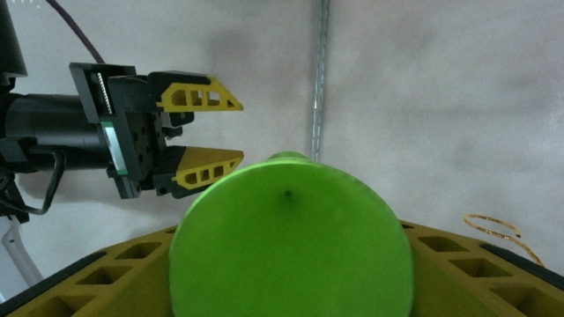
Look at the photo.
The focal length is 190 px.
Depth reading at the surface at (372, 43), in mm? 628
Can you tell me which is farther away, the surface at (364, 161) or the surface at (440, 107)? surface at (364, 161)
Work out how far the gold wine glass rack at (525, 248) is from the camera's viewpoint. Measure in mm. 194
